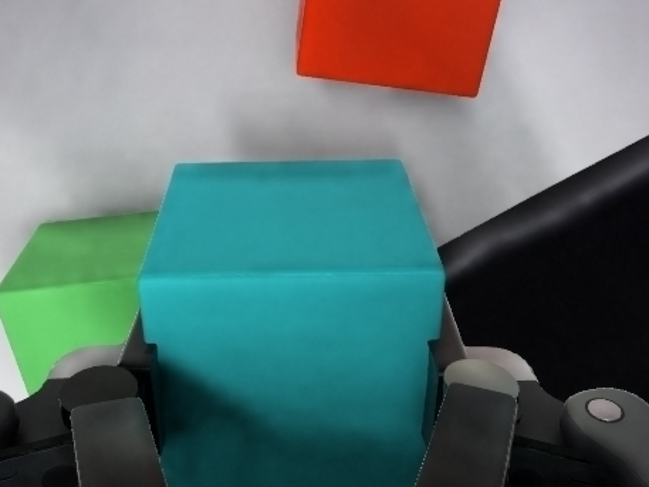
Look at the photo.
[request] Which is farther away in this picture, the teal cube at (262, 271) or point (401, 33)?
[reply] point (401, 33)
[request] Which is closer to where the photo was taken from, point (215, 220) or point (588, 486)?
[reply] point (588, 486)
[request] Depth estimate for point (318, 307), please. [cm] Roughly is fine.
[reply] 13
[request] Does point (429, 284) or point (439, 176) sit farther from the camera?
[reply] point (439, 176)
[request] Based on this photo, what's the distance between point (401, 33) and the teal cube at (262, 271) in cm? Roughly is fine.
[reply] 11
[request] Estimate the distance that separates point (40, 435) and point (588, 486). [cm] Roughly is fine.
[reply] 9
